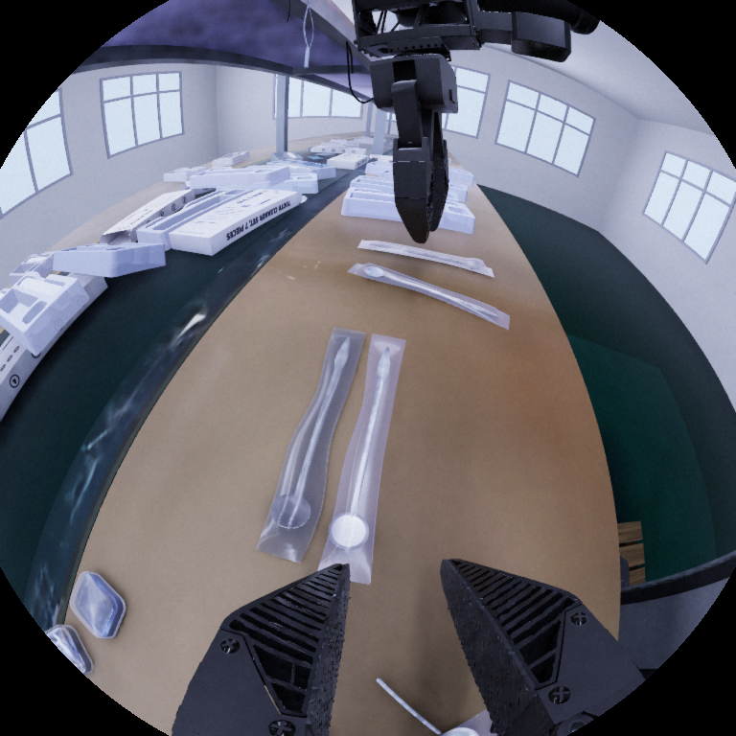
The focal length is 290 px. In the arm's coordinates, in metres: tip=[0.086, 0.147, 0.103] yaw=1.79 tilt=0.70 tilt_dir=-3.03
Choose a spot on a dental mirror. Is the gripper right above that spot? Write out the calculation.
Dental mirror: pixel (356, 529)
Spot straight below the gripper: (378, 571)
Gap right in the picture: about -0.012 m
Gap up in the picture: about 0.022 m
Picture right, in the arm's axes = (cos(yaw), sin(yaw)) = (cos(1.79), sin(1.79)) = (-0.217, 0.976)
Picture up, in the arm's axes = (-sin(yaw), cos(yaw)) = (-0.976, -0.217)
Move = gap right * picture right + gap up * picture up = -0.012 * (-0.217, 0.976) + 0.022 * (-0.976, -0.217) = (-0.019, -0.016) m
Goal = tip + move = (0.086, 0.147) + (-0.019, -0.016) = (0.067, 0.131) m
Distance to move = sqrt((-0.019)^2 + (-0.016)^2) = 0.025 m
Lined up (within 0.02 m)? 0.025 >= 0.02, so no
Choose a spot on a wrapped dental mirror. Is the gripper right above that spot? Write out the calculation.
Wrapped dental mirror: pixel (292, 496)
Spot straight below the gripper: (378, 571)
Gap right in the picture: about -0.048 m
Gap up in the picture: about 0.038 m
Picture right, in the arm's axes = (cos(yaw), sin(yaw)) = (cos(1.79), sin(1.79)) = (-0.217, 0.976)
Picture up, in the arm's axes = (-sin(yaw), cos(yaw)) = (-0.976, -0.217)
Move = gap right * picture right + gap up * picture up = -0.048 * (-0.217, 0.976) + 0.038 * (-0.976, -0.217) = (-0.027, -0.055) m
Goal = tip + move = (0.086, 0.147) + (-0.027, -0.055) = (0.059, 0.092) m
Distance to move = sqrt((-0.027)^2 + (-0.055)^2) = 0.061 m
Lined up (within 0.02 m)? 0.061 >= 0.02, so no
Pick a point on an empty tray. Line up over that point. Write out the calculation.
Empty tray: pixel (46, 321)
Spot straight below the gripper: (378, 571)
Gap right in the picture: about -0.354 m
Gap up in the picture: about 0.142 m
Picture right, in the arm's axes = (cos(yaw), sin(yaw)) = (cos(1.79), sin(1.79)) = (-0.217, 0.976)
Picture up, in the arm's axes = (-sin(yaw), cos(yaw)) = (-0.976, -0.217)
Move = gap right * picture right + gap up * picture up = -0.354 * (-0.217, 0.976) + 0.142 * (-0.976, -0.217) = (-0.062, -0.376) m
Goal = tip + move = (0.086, 0.147) + (-0.062, -0.376) = (0.024, -0.229) m
Distance to move = sqrt((-0.062)^2 + (-0.376)^2) = 0.381 m
Lined up before the move (within 0.02 m)? 0.381 >= 0.02, so no
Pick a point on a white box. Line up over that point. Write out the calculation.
White box: pixel (205, 234)
Spot straight below the gripper: (378, 571)
Gap right in the picture: about -0.234 m
Gap up in the picture: about 0.351 m
Picture right, in the arm's axes = (cos(yaw), sin(yaw)) = (cos(1.79), sin(1.79)) = (-0.217, 0.976)
Picture up, in the arm's axes = (-sin(yaw), cos(yaw)) = (-0.976, -0.217)
Move = gap right * picture right + gap up * picture up = -0.234 * (-0.217, 0.976) + 0.351 * (-0.976, -0.217) = (-0.292, -0.305) m
Goal = tip + move = (0.086, 0.147) + (-0.292, -0.305) = (-0.206, -0.158) m
Distance to move = sqrt((-0.292)^2 + (-0.305)^2) = 0.422 m
Lined up before the move (within 0.02 m)? 0.422 >= 0.02, so no
